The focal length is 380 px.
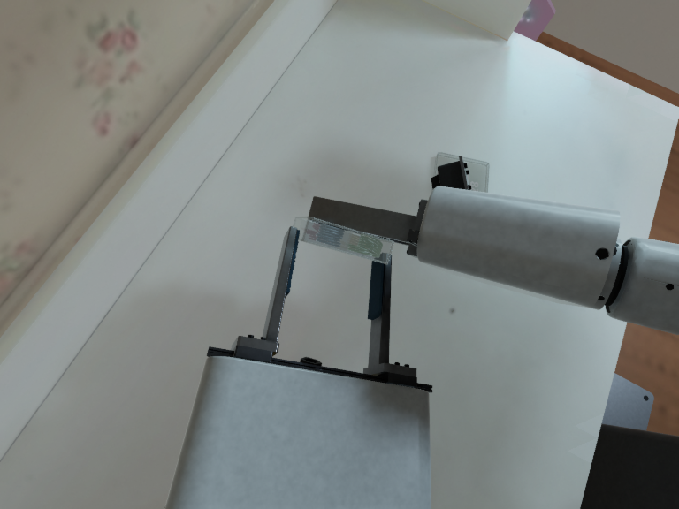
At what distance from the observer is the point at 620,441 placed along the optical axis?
515mm

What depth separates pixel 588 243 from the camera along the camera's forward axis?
0.569ft

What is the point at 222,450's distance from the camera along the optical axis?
21.0 cm

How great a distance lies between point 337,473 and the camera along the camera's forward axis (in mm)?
227

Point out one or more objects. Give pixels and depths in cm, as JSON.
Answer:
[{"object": "small clear plastic box", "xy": [368, 246], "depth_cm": 29.2}]

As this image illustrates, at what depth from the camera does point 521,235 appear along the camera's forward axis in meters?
0.185

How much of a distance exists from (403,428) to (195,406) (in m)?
0.132

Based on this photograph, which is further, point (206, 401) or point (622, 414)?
point (622, 414)

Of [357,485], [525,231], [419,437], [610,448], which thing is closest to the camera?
[525,231]

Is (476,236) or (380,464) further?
(380,464)

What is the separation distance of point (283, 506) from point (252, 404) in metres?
0.056

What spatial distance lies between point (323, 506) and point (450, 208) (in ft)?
0.593

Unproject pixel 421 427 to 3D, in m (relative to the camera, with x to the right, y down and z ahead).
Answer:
(0.055, 0.116, 0.258)

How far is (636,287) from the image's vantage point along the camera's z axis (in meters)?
0.211

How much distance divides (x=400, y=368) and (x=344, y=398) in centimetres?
5.0

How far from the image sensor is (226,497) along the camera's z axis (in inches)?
7.96

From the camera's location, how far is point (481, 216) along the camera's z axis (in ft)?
0.635

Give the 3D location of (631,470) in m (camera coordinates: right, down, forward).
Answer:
(0.364, 0.269, 0.477)
